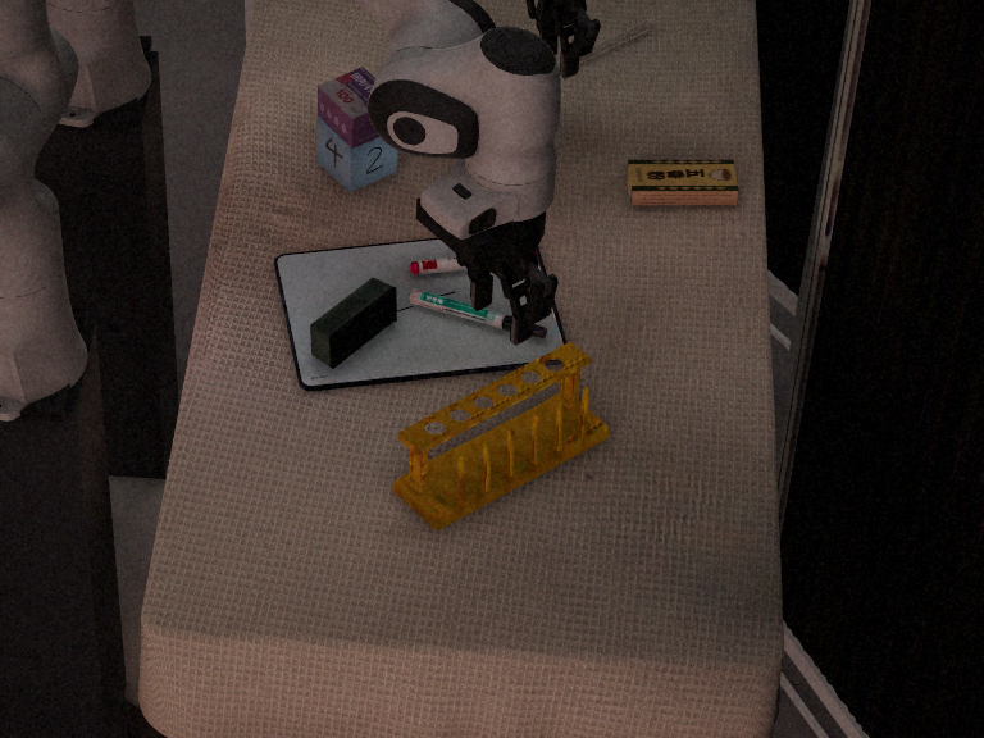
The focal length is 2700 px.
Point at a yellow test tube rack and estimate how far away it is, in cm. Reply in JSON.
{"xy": [508, 468], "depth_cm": 280.8}
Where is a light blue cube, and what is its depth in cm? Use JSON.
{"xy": [367, 156], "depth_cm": 314.2}
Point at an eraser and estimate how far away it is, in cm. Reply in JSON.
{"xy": [332, 333], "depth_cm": 290.7}
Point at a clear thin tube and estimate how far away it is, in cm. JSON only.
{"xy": [646, 27], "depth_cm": 340.0}
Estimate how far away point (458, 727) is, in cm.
273.5
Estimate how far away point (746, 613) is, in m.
2.71
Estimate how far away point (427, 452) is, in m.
2.76
